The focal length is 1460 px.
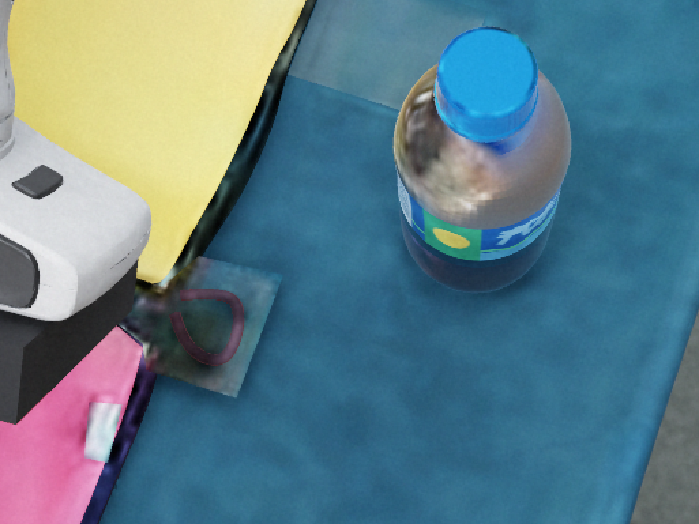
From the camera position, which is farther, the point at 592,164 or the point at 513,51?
the point at 592,164

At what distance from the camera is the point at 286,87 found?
0.615 m

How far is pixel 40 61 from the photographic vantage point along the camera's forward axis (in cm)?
62.1

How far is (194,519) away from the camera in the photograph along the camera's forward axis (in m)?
0.568

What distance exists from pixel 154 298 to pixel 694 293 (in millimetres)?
216

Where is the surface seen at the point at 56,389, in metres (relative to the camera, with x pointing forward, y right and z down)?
(0.582, -0.117, 0.051)

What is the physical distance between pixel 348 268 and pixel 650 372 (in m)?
0.127

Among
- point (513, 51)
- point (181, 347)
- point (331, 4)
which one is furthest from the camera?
point (331, 4)

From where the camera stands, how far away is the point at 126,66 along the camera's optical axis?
61.8cm

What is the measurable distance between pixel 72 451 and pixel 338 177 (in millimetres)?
154

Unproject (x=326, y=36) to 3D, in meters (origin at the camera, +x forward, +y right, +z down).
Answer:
(0.620, -0.010, -0.096)

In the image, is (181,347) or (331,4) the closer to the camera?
(181,347)

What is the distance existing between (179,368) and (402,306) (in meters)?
0.093

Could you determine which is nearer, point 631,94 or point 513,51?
point 513,51

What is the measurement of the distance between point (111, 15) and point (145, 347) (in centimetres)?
14.8

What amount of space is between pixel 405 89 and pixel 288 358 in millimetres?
124

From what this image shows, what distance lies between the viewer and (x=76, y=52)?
0.622m

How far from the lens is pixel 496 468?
1.857 ft

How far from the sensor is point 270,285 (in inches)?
23.12

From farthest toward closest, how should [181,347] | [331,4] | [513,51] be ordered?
[331,4] > [181,347] > [513,51]

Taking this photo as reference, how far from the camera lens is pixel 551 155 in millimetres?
472

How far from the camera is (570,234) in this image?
0.590 meters

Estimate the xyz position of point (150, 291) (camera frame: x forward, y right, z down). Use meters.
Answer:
(0.590, -0.081, 0.012)
